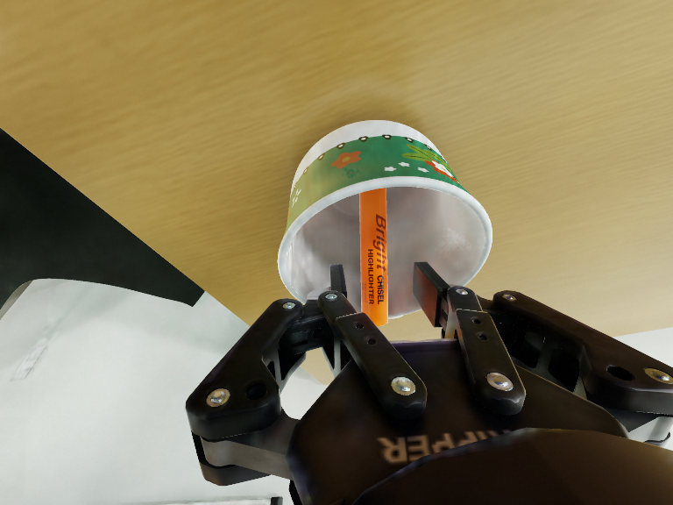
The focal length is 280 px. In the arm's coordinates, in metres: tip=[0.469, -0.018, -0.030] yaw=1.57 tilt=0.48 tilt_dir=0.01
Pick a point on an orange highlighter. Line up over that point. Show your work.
Orange highlighter: at (371, 285)
Going straight down, the gripper lands at: (374, 262)
Error right in the image ≈ -0.002 m
Error up in the image ≈ -0.010 m
Image right, in the arm's axes = (cos(yaw), sin(yaw)) = (cos(1.57), sin(1.57)) = (0.001, 1.000)
Image up, in the arm's axes = (-sin(yaw), cos(yaw)) = (-1.000, 0.001)
Move = error right × image right + error up × image up = -0.002 × (0.001, 1.000) + (-0.010) × (-1.000, 0.001) = (0.010, -0.002) m
New position = tip + move = (0.469, -0.018) + (0.010, -0.002) = (0.479, -0.020) m
Length of the move = √(0.010² + (-0.002)²) = 0.010 m
Lined up before the move (within 0.02 m)? 0.010 < 0.02, so yes
